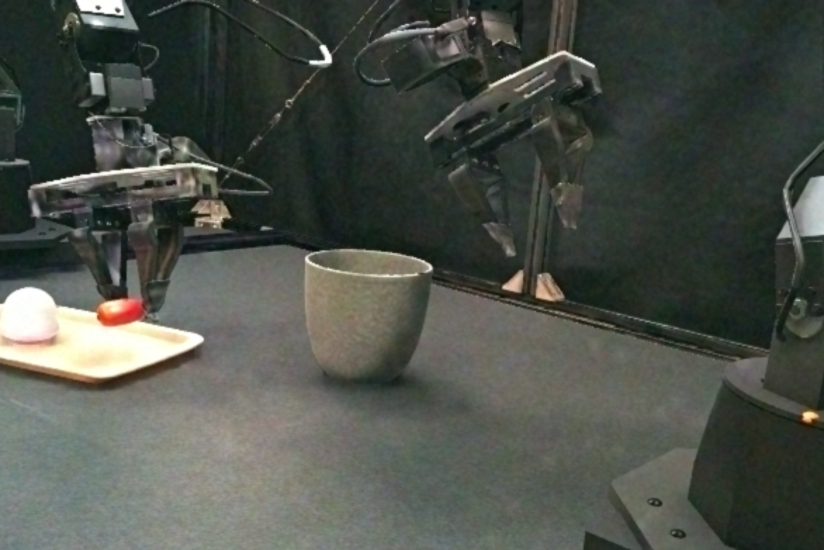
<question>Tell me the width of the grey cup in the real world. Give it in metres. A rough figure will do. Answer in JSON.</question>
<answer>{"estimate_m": 0.10}</answer>
